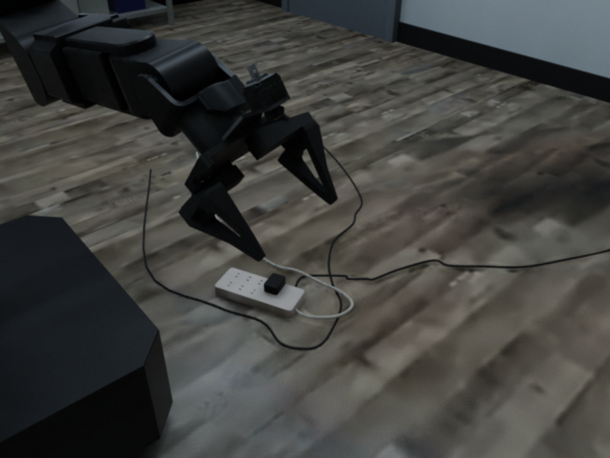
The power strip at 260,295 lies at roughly 1.5 meters from the camera.
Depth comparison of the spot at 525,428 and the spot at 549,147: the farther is the spot at 549,147.
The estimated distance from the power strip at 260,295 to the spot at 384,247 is 0.4 meters.
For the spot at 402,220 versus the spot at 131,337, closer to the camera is the spot at 131,337.
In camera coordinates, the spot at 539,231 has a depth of 1.8 meters.
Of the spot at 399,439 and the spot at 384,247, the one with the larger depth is the spot at 384,247.
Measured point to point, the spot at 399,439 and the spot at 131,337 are 0.6 meters apart.
